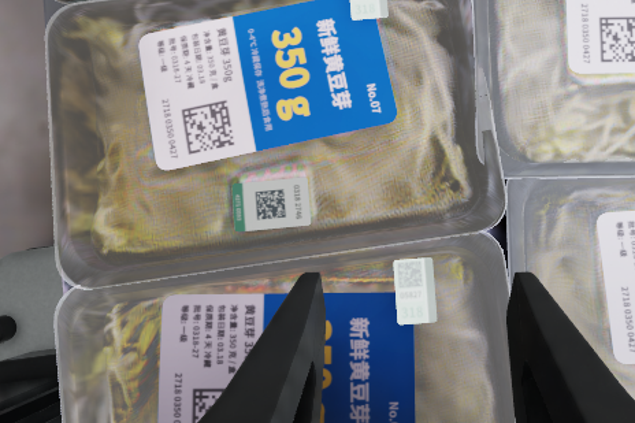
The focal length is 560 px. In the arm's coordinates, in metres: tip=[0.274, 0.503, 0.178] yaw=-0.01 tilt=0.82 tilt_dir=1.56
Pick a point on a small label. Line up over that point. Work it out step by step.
Small label: at (411, 301)
Spot straight below the gripper: (408, 264)
Gap right in the picture ≈ 0.001 m
Gap up in the picture ≈ -0.015 m
Picture right, in the arm's axes = (cos(yaw), sin(yaw)) = (cos(-0.01), sin(-0.01)) = (1.000, -0.010)
Picture up, in the arm's axes = (-sin(yaw), cos(yaw)) = (0.010, 1.000)
Move = gap right × picture right + gap up × picture up = 0.001 × (1.000, -0.010) + (-0.015) × (0.010, 1.000) = (0.001, -0.015) m
New position = tip + move = (0.274, 0.503) + (0.001, -0.015) = (0.275, 0.488) m
Distance to move = √(0.001² + (-0.015)²) = 0.015 m
Lined up already (within 0.02 m)? 0.015 < 0.02, so yes
